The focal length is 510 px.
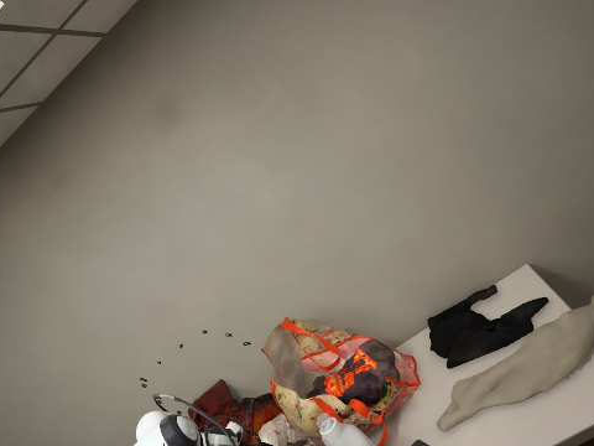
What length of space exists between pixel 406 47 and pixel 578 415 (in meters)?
1.168

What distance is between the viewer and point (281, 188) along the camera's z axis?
1881mm

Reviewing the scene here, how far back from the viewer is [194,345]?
2.109m

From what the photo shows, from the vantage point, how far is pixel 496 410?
4.795ft

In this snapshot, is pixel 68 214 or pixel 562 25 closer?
pixel 562 25

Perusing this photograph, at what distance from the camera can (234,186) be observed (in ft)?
6.190

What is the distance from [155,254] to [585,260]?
1.594m

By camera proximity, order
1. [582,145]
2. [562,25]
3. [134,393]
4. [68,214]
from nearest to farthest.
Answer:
[562,25] → [582,145] → [68,214] → [134,393]

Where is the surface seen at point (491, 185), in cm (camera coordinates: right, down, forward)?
(67.8, -13.2, 184.1)

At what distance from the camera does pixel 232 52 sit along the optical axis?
1.739m

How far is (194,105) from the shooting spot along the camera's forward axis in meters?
1.801

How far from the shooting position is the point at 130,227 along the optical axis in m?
1.958

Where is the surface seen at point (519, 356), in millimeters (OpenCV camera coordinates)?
(608, 366, 1453)

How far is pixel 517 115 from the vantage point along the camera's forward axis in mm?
1763

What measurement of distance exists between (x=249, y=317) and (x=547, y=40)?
1.427m

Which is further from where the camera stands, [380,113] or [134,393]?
[134,393]

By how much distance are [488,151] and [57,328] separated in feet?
6.024
